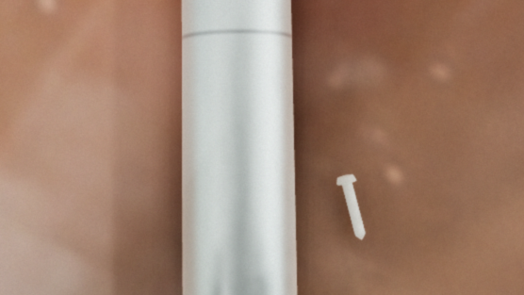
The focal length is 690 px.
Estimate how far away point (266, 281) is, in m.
0.10
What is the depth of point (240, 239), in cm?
10.4
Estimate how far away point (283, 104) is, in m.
0.11
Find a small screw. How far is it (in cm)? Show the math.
Position in the image: (357, 222)
Opposite edges: (345, 175), (355, 235)
Size in the image = sqrt((355 - 345)**2 + (235 - 175)**2) = 61 px
Actual size ~ 1.1 cm
Depth = focal length * actual size / size in the image = 690 * 1.1 / 61 = 12.4 cm
